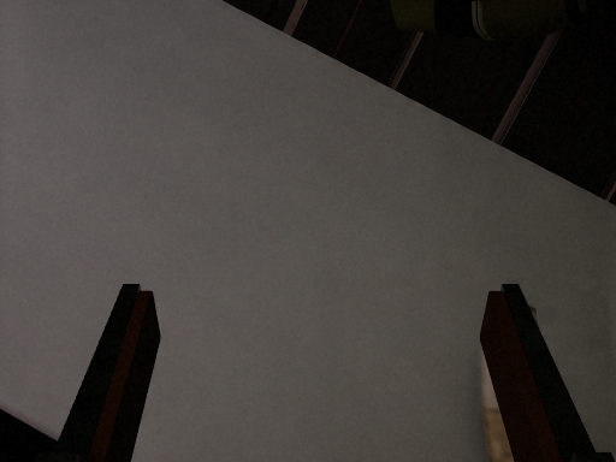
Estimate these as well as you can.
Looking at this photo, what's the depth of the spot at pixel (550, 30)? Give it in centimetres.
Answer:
30.9 cm
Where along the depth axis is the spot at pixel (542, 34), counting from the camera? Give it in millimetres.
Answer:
312 mm
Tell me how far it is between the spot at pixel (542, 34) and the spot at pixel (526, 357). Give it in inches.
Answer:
8.7 in
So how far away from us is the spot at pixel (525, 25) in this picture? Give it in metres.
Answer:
0.306 m
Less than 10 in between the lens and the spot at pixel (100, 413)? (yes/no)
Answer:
yes
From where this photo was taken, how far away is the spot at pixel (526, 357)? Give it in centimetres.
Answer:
13.4 cm
